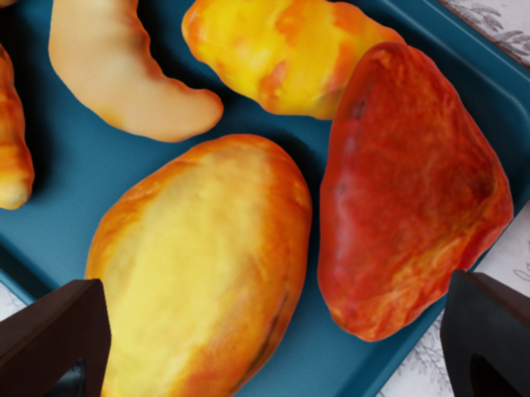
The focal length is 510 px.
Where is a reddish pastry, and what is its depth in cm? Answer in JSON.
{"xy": [400, 255], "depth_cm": 23.9}
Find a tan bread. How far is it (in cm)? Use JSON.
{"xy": [113, 72], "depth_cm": 25.6}
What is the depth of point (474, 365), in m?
0.08
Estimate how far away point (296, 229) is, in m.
0.24
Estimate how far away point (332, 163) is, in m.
0.24
